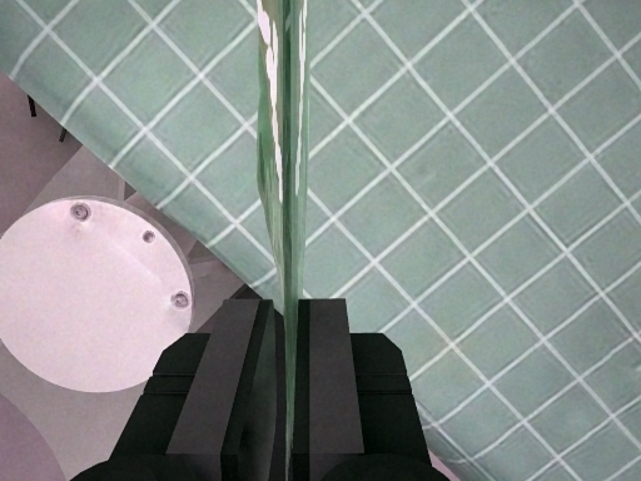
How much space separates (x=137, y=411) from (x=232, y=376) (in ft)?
0.038

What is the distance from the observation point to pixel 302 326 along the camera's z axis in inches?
3.29

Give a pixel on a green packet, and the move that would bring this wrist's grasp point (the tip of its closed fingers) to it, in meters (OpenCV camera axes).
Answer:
(289, 177), offset (-0.002, -0.034, 0.050)

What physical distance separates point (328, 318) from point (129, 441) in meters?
0.029

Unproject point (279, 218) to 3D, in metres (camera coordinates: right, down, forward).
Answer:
(-0.005, -0.003, 0.086)

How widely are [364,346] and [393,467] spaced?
0.033m

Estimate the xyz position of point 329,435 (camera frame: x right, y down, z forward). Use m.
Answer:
(0.001, 0.019, 0.062)

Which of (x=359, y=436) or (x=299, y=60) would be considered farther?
(x=299, y=60)

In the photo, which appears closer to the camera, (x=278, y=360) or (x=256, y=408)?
(x=256, y=408)

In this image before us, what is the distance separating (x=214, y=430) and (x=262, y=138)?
0.148 feet

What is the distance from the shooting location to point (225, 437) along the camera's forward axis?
6.2 centimetres

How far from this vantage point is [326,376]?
7.2 cm

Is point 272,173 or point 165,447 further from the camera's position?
point 272,173

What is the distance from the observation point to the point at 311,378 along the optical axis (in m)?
0.072

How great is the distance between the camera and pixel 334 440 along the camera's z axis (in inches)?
2.43

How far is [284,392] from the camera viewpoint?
0.742m

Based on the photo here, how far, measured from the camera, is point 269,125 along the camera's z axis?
89 mm

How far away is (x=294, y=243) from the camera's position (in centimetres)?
8.2
